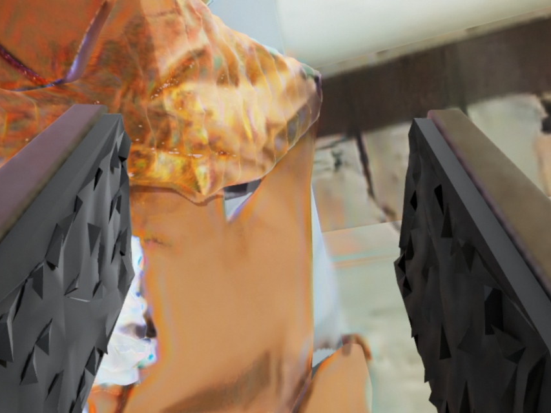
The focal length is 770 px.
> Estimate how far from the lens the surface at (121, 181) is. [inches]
3.5
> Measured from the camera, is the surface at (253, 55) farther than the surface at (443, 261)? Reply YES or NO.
YES.
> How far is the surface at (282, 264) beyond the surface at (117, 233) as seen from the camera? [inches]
20.3
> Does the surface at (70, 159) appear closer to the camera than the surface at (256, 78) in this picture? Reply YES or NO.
YES.
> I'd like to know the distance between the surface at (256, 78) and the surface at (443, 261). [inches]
20.1
